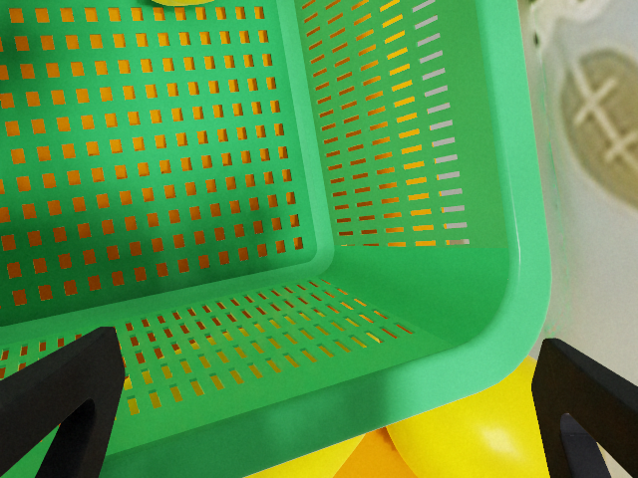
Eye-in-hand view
<question>The green plastic basket located at column 504, row 292 closer than 30 cm to the lens?</question>
<answer>Yes</answer>
<question>Between pixel column 79, row 416 and pixel column 95, row 22, which is nearer the lens?</question>
<answer>pixel column 79, row 416</answer>
<question>Which object, pixel column 316, row 139 or pixel column 75, row 87, has more distance to the camera?</question>
<answer>pixel column 316, row 139</answer>
<question>Is pixel column 135, row 108 farther from the camera than pixel column 525, row 304, or is it the other way around?</question>
<answer>pixel column 135, row 108</answer>
<question>How far away from the viewer does pixel column 223, row 472 sit, in centimeters?</question>
<answer>14.2</answer>
